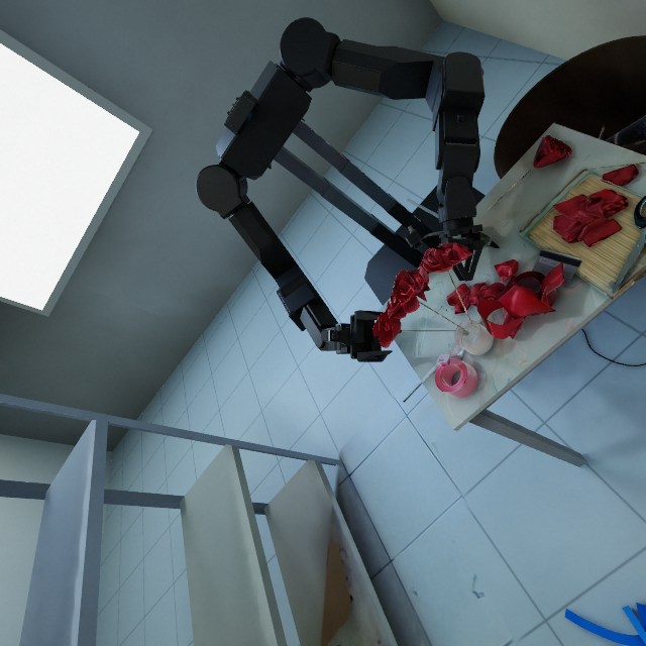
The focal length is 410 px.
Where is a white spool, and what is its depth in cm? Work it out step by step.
Location: (473, 341)
Edge pixels: (465, 349), (481, 325)
Apparent span = √((481 − 465)² + (349 − 325)²) = 29 px
Actual span ≈ 5.7 cm
Depth = focal length × actual span / apparent span = 410 × 5.7 / 29 = 80.6 cm
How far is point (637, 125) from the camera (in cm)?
117.9
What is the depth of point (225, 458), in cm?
156.1
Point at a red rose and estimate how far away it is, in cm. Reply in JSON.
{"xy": [388, 329], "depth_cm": 73.8}
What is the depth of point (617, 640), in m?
1.022
